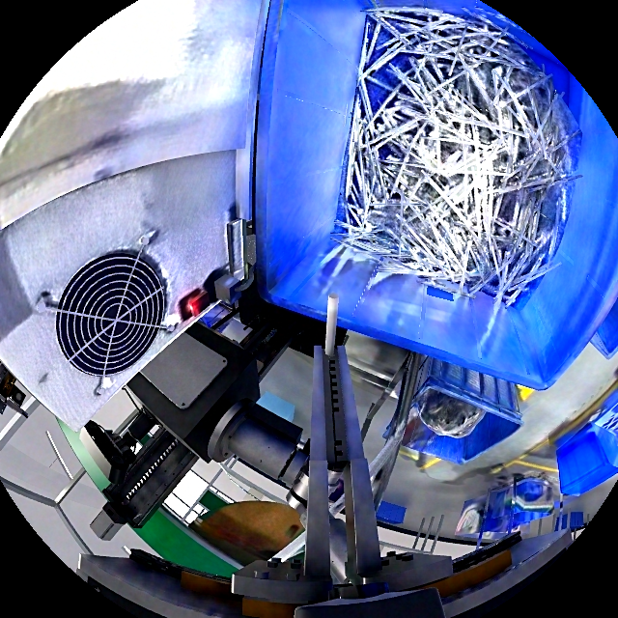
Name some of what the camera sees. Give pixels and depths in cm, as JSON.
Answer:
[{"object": "thin straight tube", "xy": [329, 347], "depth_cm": 10.6}]

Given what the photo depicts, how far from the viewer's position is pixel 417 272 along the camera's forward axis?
14.02 inches

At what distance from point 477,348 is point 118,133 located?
0.425 metres

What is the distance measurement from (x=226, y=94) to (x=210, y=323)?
1352 millimetres

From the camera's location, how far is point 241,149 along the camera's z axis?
0.717 ft

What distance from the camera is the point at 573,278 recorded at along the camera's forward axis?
0.191m

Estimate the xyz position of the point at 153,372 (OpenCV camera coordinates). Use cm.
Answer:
(-32.0, 13.0, 41.6)

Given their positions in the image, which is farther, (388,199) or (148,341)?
(388,199)

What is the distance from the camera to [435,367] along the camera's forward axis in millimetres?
964

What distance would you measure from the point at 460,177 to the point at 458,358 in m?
0.269

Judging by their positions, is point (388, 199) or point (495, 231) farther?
point (388, 199)

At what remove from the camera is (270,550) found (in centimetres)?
48.0

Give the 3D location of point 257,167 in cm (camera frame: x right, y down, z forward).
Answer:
(-5.6, -15.3, 22.9)

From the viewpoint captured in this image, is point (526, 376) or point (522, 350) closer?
point (526, 376)

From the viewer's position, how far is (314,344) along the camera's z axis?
978 mm

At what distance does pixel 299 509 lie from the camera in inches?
13.13

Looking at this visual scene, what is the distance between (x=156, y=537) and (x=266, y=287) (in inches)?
34.93

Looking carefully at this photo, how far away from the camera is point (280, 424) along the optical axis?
1.421 feet
